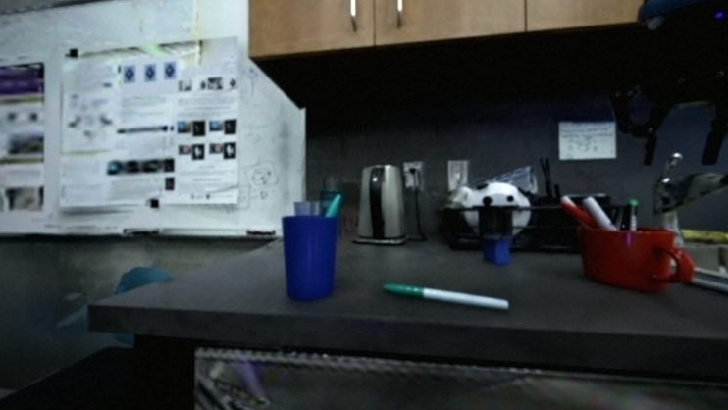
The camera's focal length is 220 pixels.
Operator: Determine whether the dark cylindrical container at (495, 229) or the white marker at (607, 223) is closer to the camera.
Options: the dark cylindrical container | the white marker
Robot: the white marker
Operator: Tell me the distance from the viewpoint to the red cup at (637, 266).
Options: 41 centimeters | 28 centimeters
Robot: 28 centimeters
Operator: Using depth, how far is the yellow sponge at (717, 237) from the dark cylindrical container at (495, 229)?
Options: 41 centimeters | 76 centimeters
Robot: 76 centimeters
Operator: Check whether the distance from the camera to the blue cup at (318, 240) is below 20 centimeters.
Options: Yes | No
Robot: No
Operator: Compared with the yellow sponge at (717, 237), is the point at (234, 126) farther from the camera?
Options: No | Yes
Robot: Yes
Operator: How long would a straight line from the silver electric kettle at (388, 205) to the white marker at (607, 223) be?
Options: 20 centimeters | 44 centimeters
Robot: 44 centimeters
